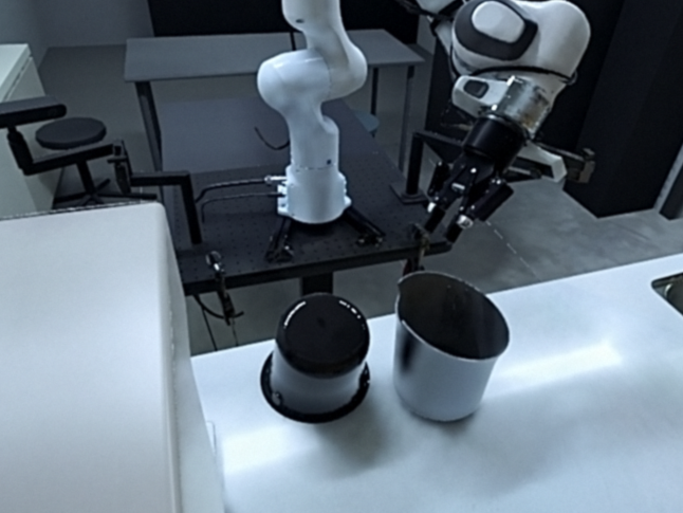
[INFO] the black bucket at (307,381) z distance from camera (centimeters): 66.7
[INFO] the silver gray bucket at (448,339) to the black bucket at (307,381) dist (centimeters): 27.6
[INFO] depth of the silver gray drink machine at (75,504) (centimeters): 25.9
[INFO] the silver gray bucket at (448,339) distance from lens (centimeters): 82.5
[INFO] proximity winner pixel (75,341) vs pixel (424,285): pixel (75,341)
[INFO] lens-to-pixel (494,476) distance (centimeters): 66.8
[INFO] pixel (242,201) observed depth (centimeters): 136.3
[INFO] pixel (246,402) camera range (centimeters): 75.9
